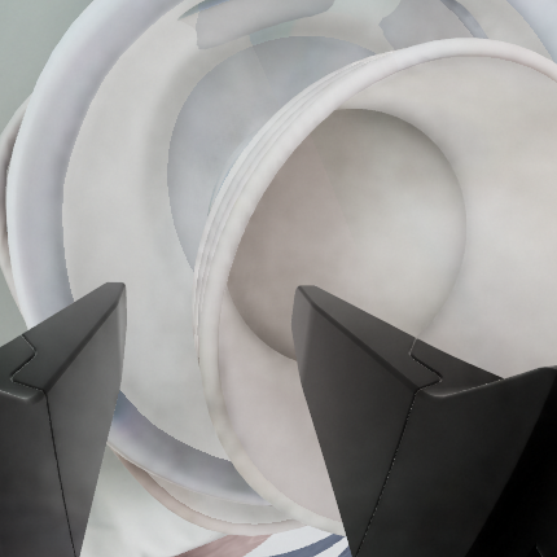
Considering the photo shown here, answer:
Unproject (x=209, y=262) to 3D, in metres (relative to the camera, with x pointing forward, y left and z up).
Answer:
(0.096, 0.013, 0.003)

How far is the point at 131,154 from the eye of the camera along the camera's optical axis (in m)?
0.158

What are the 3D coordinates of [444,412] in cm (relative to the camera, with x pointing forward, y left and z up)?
(5.9, -2.0, -1.6)

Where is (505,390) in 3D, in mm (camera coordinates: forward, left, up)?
(49, -23, -11)

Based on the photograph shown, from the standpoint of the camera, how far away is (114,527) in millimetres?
223

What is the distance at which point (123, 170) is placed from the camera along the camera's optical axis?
0.154 m

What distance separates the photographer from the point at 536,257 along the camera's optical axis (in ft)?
0.502

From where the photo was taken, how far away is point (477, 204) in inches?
6.80

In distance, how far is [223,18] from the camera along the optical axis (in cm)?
14.2

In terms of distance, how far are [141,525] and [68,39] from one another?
0.697 ft

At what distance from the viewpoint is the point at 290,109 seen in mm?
98

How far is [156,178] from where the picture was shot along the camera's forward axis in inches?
7.06

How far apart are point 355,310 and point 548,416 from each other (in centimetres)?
5.3

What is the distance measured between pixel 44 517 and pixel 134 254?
116 millimetres

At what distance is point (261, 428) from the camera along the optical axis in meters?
0.123

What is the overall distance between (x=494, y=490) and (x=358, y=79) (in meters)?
0.067

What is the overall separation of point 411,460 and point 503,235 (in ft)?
0.396
